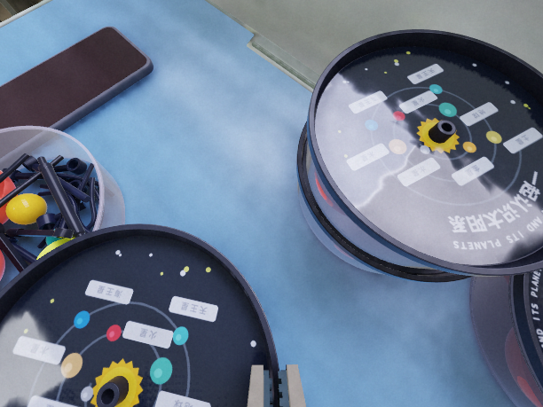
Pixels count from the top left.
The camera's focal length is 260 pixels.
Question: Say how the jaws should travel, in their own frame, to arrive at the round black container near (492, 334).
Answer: Right 0.119 m / down 0.022 m / forward 0.040 m.

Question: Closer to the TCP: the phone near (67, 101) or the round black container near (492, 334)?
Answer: The round black container.

